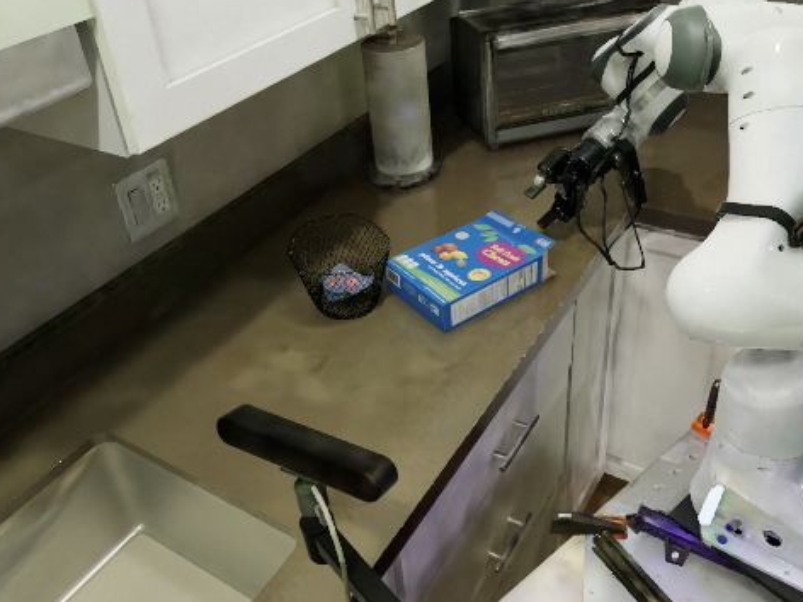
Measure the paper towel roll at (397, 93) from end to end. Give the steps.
Physical span ≈ 29.3 cm
Opposite edges: (392, 44), (406, 178)
Apparent span = √((406 − 392)² + (178 − 44)²) = 135 px
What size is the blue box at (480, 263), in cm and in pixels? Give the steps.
Physical span ≈ 26.6 cm
Opposite edges: (405, 302), (540, 234)
Apparent span = √((540 − 405)² + (302 − 234)²) = 151 px
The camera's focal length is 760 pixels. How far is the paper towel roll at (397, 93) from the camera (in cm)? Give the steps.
Depth = focal length × physical span / apparent span = 760 × 29.3 / 135 = 164.9 cm
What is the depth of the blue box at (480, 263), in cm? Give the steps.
Depth = focal length × physical span / apparent span = 760 × 26.6 / 151 = 133.9 cm
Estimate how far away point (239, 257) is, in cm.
148.8
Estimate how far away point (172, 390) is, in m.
1.180
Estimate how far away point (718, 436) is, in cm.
92.5
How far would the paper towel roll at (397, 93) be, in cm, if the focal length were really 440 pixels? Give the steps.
Depth = focal length × physical span / apparent span = 440 × 29.3 / 135 = 95.5 cm
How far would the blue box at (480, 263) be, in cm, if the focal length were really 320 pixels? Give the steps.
Depth = focal length × physical span / apparent span = 320 × 26.6 / 151 = 56.4 cm
